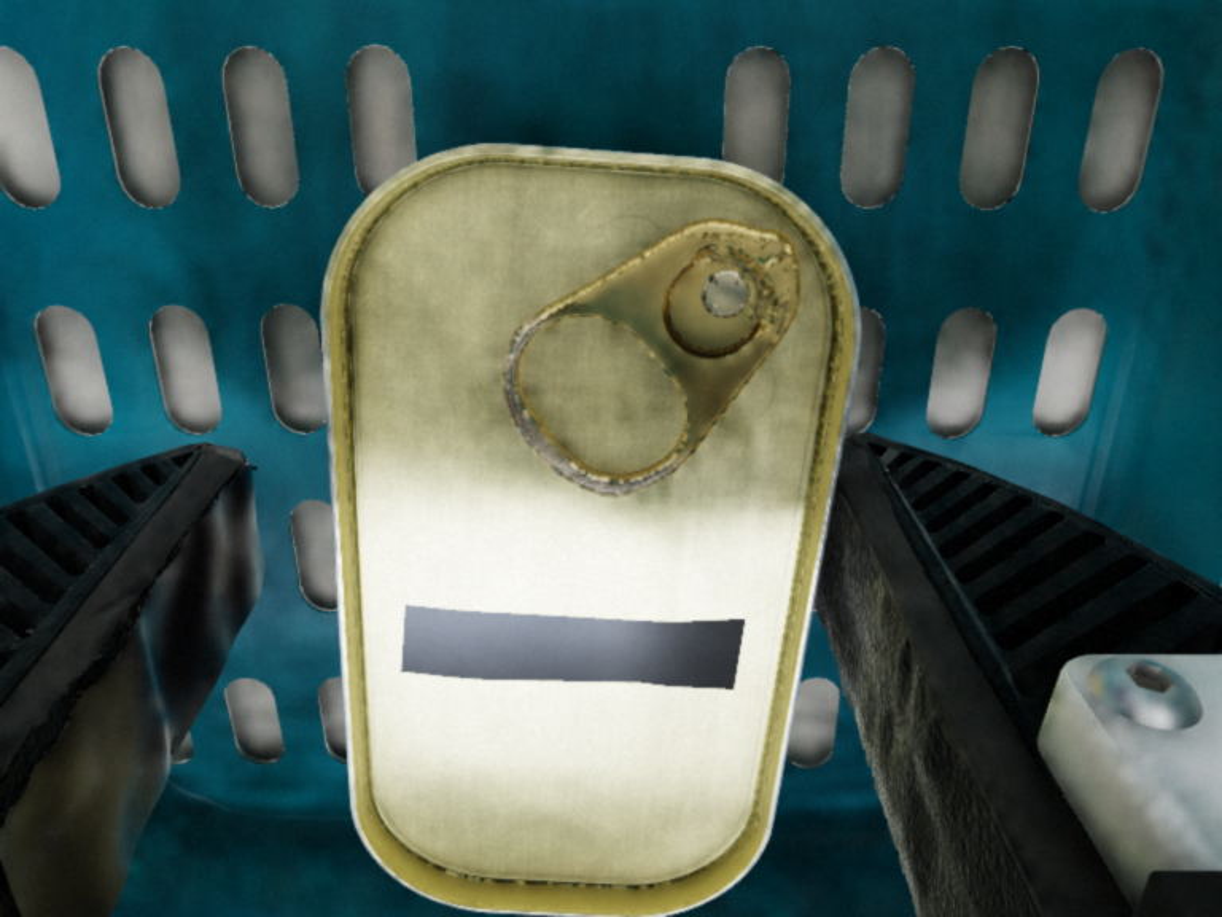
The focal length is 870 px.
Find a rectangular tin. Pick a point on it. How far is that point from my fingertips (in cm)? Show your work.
Where the fingertips would meet: pixel (545, 503), depth ≈ 12.6 cm
Rectangular tin: pixel (519, 527), depth ≈ 10.1 cm
Ahead = object depth - fingertip depth = 10.1 - 12.6 = -2.5 cm
Right of the fingertips ≈ -0.1 cm
Down from the fingertips ≈ 0.2 cm
Total distance = sqrt(ahead^2 + right^2 + down^2) = sqrt((-2.5)^2 + (-0.1)^2 + 0.2^2) = 2.5 cm
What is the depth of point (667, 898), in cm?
12.2
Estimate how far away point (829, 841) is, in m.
0.180
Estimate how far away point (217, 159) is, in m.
0.131
